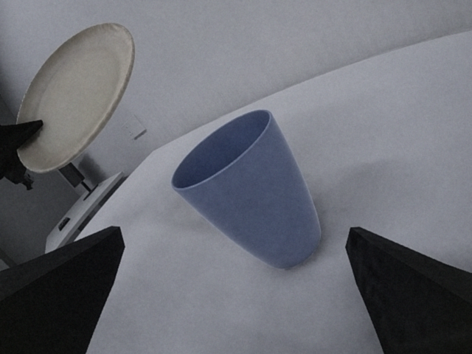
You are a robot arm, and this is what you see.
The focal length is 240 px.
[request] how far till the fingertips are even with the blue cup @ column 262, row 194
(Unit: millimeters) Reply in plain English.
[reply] Roughly 45 mm.
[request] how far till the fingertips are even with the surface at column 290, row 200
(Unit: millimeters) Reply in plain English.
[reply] Roughly 55 mm.
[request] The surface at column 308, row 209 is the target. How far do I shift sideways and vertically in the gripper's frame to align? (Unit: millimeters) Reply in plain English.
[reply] Shift 48 mm right and 21 mm down.
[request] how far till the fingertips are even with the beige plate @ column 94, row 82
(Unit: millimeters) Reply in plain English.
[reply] Roughly 170 mm.
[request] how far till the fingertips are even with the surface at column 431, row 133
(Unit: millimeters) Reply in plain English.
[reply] Roughly 107 mm.
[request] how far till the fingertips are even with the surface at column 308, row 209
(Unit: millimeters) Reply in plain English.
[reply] Roughly 66 mm.
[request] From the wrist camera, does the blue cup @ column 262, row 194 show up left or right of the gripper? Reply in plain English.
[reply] That's right.
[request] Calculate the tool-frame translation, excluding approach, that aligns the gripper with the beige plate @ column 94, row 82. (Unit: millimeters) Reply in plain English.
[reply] You'd move 156 mm left and 76 mm up.
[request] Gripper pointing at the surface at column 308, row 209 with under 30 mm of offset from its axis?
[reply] no
